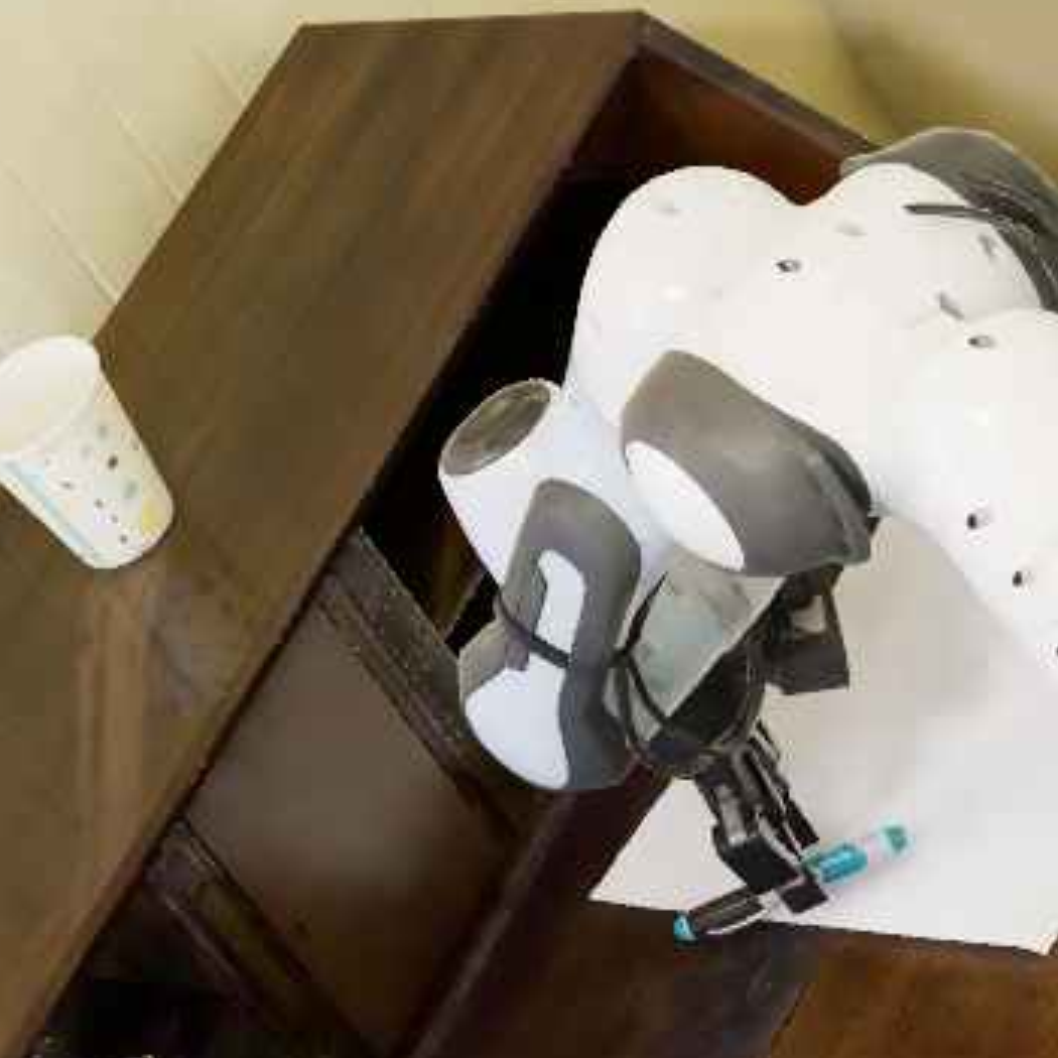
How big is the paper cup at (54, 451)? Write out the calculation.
Real size ~ 13.0 cm
Edge pixels: (5, 357), (114, 567)
Apparent size = sqrt((114 - 5)**2 + (567 - 357)**2) = 237 px
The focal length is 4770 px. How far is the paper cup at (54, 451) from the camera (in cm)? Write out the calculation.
Distance from the camera = focal length * real size / apparent size = 4770 * 13.0 / 237 = 261.6 cm
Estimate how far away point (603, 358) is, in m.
2.057
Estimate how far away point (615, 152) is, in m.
2.871
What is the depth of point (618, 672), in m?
2.240
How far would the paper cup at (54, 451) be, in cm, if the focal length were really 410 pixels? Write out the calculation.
Distance from the camera = focal length * real size / apparent size = 410 * 13.0 / 237 = 22.5 cm
